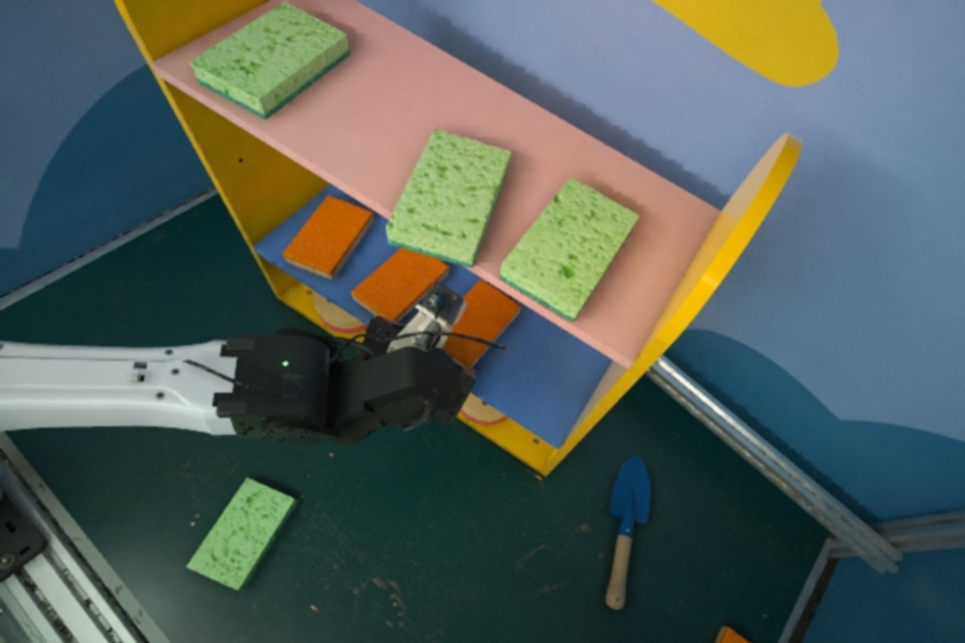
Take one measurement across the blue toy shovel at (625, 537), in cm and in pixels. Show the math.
Real span ≈ 21.2 cm
Edges: (619, 609), (634, 455)
Span in pixels = √((634 - 619)² + (609 - 455)²) = 155 px
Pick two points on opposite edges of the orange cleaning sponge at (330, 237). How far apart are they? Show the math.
Real span ≈ 7.2 cm
Edges: (307, 221), (352, 252)
Span in pixels = √((352 - 307)² + (252 - 221)²) = 55 px
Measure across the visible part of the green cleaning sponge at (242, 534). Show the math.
Real span ≈ 7.3 cm
Edges: (218, 519), (268, 550)
Span in pixels = √((268 - 218)² + (550 - 519)²) = 59 px
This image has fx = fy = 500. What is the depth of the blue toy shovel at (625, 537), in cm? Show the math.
Distance = focal length × real span / span in pixels = 500 × 21.2 / 155 = 68.4 cm
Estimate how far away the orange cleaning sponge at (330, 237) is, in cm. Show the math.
Distance = focal length × real span / span in pixels = 500 × 7.2 / 55 = 65.5 cm
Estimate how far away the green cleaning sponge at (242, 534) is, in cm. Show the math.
Distance = focal length × real span / span in pixels = 500 × 7.3 / 59 = 61.9 cm
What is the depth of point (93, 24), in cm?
63.4
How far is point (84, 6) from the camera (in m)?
0.616
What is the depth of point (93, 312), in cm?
73.1
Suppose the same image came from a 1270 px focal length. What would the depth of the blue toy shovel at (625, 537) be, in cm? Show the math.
Distance = focal length × real span / span in pixels = 1270 × 21.2 / 155 = 173.7 cm
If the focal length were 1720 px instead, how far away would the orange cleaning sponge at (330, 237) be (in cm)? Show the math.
Distance = focal length × real span / span in pixels = 1720 × 7.2 / 55 = 225.2 cm
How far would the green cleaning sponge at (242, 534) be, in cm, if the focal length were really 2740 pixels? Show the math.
Distance = focal length × real span / span in pixels = 2740 × 7.3 / 59 = 339.0 cm
